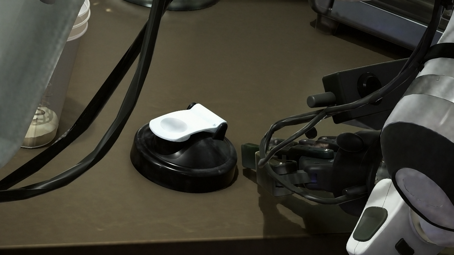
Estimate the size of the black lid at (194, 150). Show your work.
Real size ≈ 8.6 cm
Endpoints: (140, 173), (226, 137)
Size in pixels = √((226 − 140)² + (173 − 137)²) = 93 px
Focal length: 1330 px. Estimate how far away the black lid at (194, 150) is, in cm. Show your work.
Depth = focal length × real size ÷ size in pixels = 1330 × 8.6 ÷ 93 = 123.0 cm
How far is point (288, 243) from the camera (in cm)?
115.4
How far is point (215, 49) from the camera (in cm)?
142.7
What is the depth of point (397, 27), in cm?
147.5
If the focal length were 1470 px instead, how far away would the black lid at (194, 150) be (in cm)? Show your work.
Depth = focal length × real size ÷ size in pixels = 1470 × 8.6 ÷ 93 = 135.9 cm
